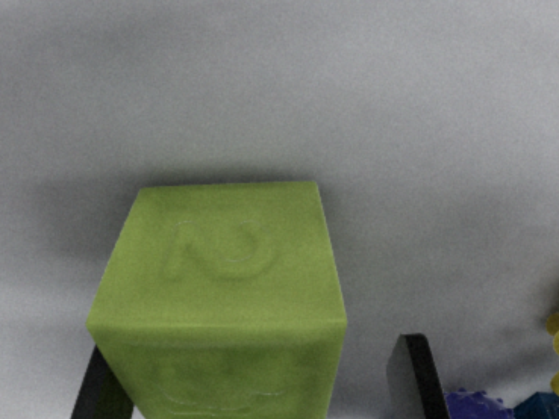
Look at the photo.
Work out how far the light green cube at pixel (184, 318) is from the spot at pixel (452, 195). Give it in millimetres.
95 mm.
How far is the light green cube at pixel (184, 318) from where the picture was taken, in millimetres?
71 mm.
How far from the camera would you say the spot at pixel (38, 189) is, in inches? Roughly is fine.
4 in.
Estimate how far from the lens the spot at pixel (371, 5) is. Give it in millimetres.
85 mm.
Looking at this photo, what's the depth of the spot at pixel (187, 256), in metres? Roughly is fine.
0.09 m.
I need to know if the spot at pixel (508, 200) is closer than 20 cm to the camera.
Yes.
